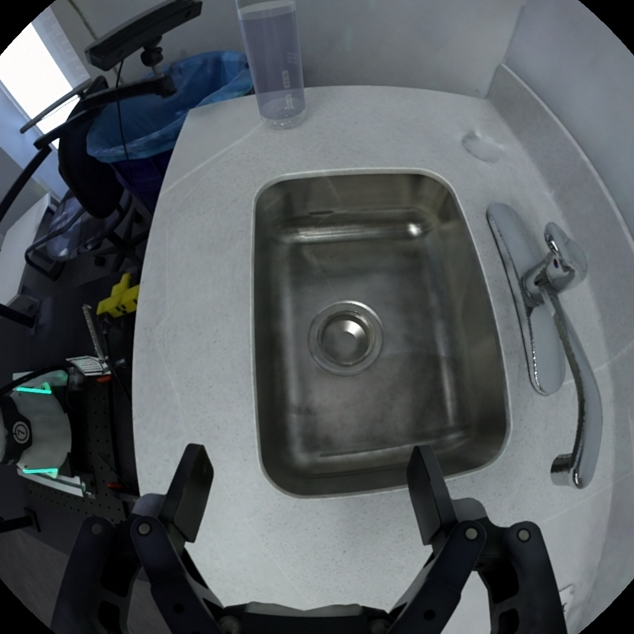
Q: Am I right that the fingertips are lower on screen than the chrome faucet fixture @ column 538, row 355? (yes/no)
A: Yes.
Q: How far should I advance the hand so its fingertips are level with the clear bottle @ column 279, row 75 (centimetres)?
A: 29.3 centimetres from the fingertips.
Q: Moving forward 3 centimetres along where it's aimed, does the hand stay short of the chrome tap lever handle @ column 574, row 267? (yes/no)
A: yes
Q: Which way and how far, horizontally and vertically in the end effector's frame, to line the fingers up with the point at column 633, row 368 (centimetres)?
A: To line the gripper up with the point at column 633, row 368 in its own frame, it should move 41.0 centimetres to the right and 4.2 centimetres down.
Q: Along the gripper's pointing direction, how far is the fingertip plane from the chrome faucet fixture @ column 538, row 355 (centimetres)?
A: Roughly 12.2 centimetres.
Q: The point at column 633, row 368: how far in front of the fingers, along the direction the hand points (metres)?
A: 0.066 metres or so.
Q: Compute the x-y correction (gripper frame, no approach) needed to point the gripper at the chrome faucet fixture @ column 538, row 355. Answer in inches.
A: The in-plane displacement from the gripper axis to the chrome faucet fixture @ column 538, row 355 amounts to 9.8 inches to the right and 1.6 inches down.
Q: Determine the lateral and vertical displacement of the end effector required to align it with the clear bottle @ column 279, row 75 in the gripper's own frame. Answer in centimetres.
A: The gripper should go 4.6 centimetres to the left and 27.5 centimetres up.
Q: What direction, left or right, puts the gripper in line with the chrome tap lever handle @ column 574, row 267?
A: Hmm, right.
